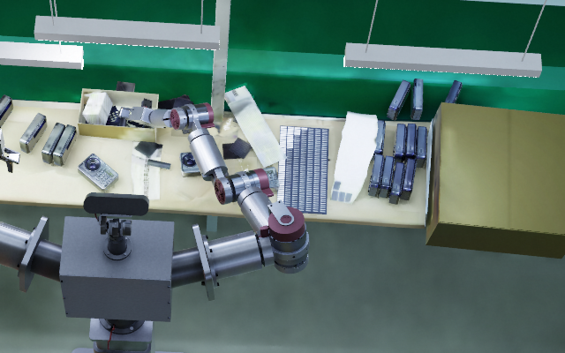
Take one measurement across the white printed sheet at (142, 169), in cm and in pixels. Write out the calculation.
Physical size: about 8.5 cm
Edge pixels: (130, 169), (159, 171)
Size in the image = sqrt((159 - 130)^2 + (171 - 169)^2) = 29 px
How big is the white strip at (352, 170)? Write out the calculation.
Physical size: about 27.9 cm
Edge pixels: (346, 202), (364, 114)
Size in the image = sqrt((364 - 346)^2 + (202 - 114)^2) = 90 px
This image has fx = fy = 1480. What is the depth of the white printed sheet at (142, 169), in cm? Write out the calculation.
Depth = focal length * physical size / size in the image = 1480 * 8.5 / 29 = 433.8 cm
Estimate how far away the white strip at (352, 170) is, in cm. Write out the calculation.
Depth = focal length * physical size / size in the image = 1480 * 27.9 / 90 = 458.8 cm
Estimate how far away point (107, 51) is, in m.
4.550
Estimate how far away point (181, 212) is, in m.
4.332
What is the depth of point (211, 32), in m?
3.668
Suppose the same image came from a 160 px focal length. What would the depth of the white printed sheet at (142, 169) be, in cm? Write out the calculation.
Depth = focal length * physical size / size in the image = 160 * 8.5 / 29 = 46.9 cm
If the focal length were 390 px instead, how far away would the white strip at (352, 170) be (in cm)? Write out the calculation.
Depth = focal length * physical size / size in the image = 390 * 27.9 / 90 = 120.9 cm
